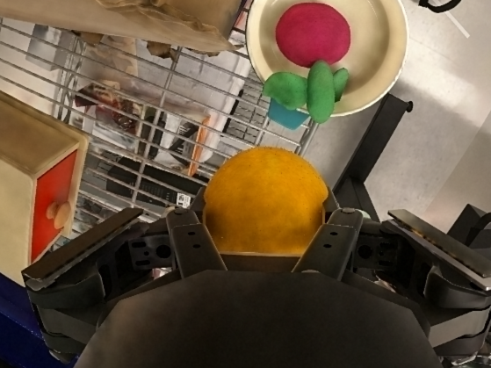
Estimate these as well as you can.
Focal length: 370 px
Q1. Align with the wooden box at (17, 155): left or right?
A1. Left

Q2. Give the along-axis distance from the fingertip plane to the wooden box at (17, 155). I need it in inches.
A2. Approximately 4 inches

